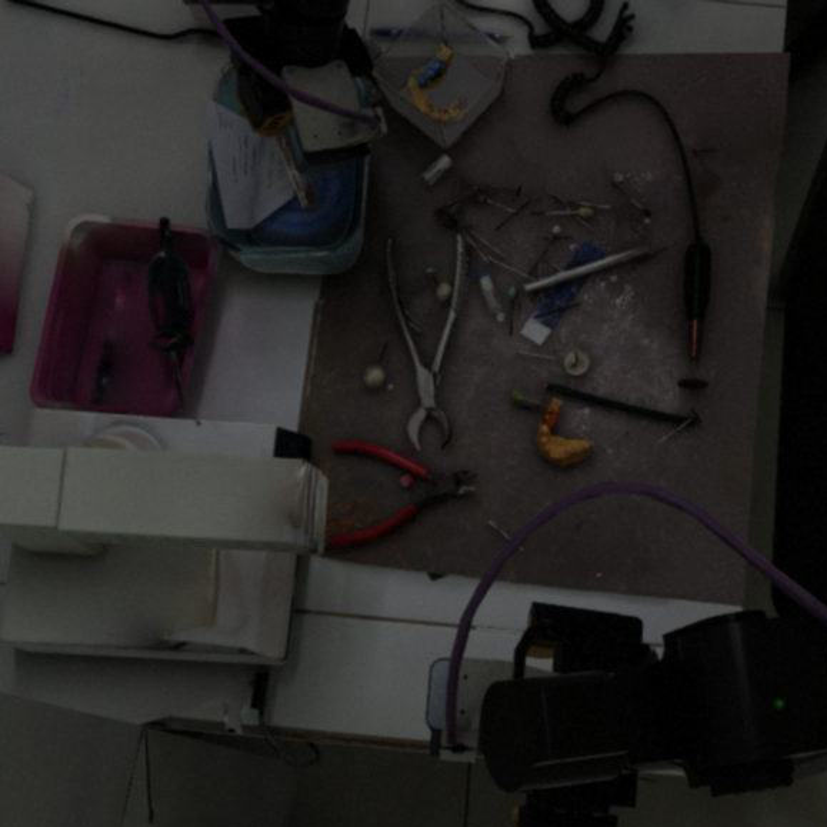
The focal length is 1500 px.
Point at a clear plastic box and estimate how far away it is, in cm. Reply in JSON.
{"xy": [469, 79], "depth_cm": 135.9}
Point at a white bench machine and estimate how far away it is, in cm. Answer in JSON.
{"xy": [120, 539], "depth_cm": 112.4}
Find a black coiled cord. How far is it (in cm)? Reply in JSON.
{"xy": [557, 32], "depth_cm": 135.4}
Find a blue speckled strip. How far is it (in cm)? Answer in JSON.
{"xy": [557, 300], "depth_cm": 132.0}
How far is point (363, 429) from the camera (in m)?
1.302
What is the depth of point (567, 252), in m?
1.330
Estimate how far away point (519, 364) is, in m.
1.311
